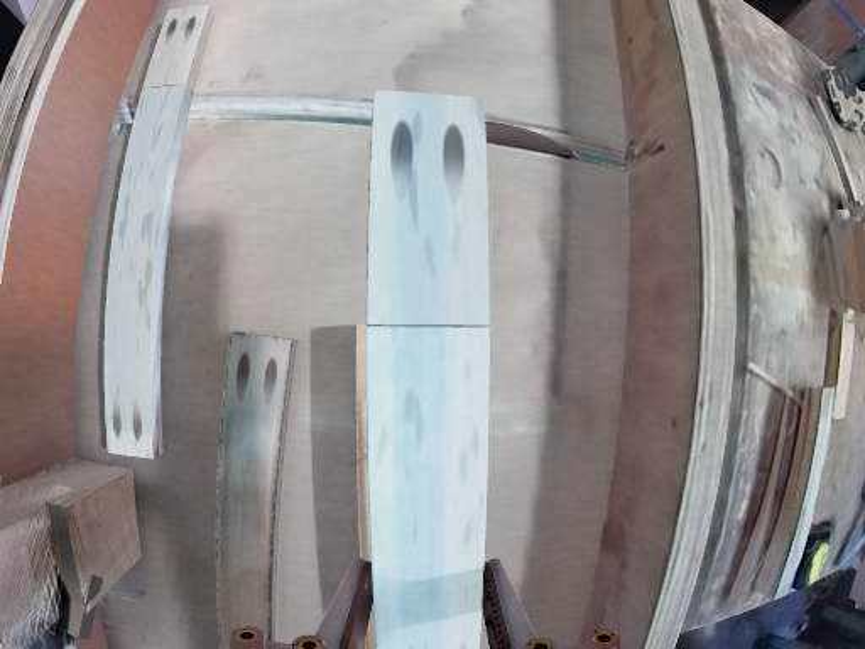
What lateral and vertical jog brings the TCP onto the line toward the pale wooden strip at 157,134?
8.5 in left, then 10.1 in up

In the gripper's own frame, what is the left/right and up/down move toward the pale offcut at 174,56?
8.5 in left, then 13.1 in up

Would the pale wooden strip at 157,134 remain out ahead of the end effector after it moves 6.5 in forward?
no

